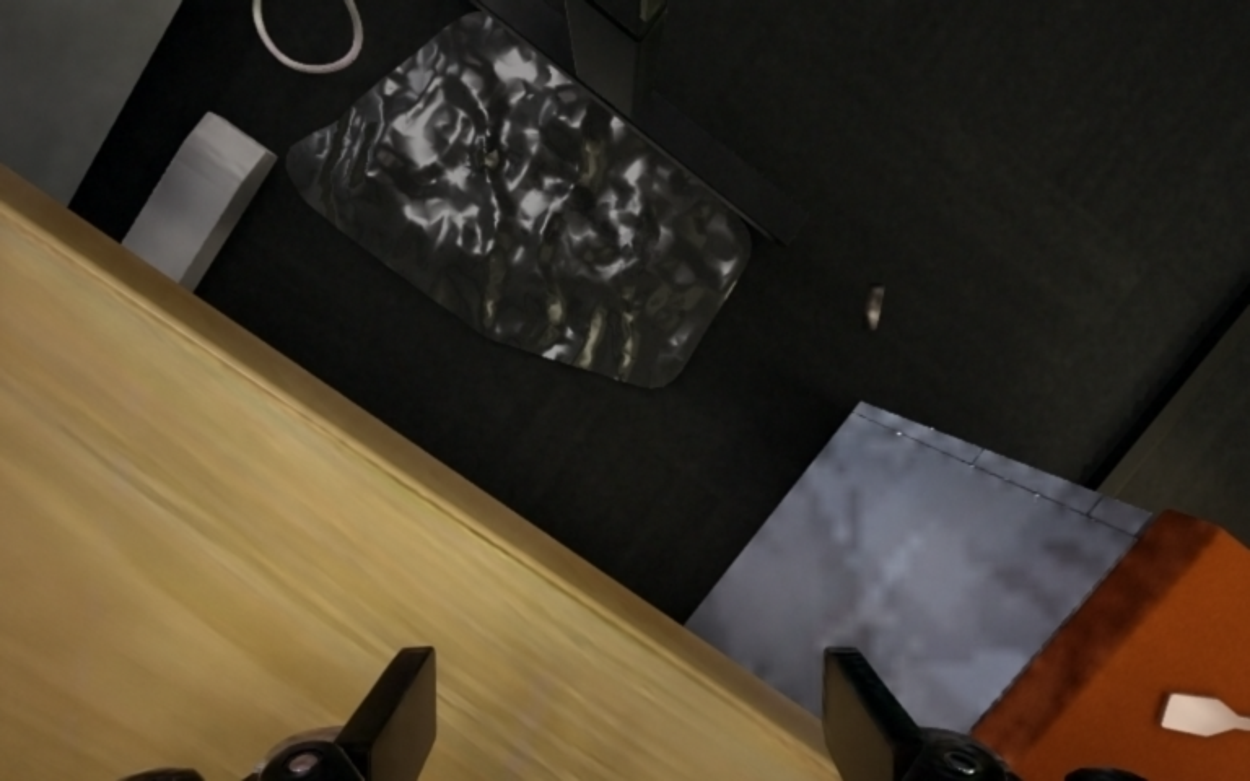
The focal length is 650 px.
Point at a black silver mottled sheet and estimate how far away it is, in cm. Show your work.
Location: (550, 174)
Opposite edges: (371, 89), (696, 346)
Apparent size = √((696 - 371)² + (346 - 89)²) = 414 px
Actual size ≈ 54.4 cm
Distance from the camera = focal length · actual size / apparent size = 650 · 54.4 / 414 = 85.4 cm
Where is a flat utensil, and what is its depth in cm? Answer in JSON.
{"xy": [1195, 721], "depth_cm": 37.6}
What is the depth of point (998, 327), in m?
0.906
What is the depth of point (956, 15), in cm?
85.2
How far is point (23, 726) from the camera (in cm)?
20.2
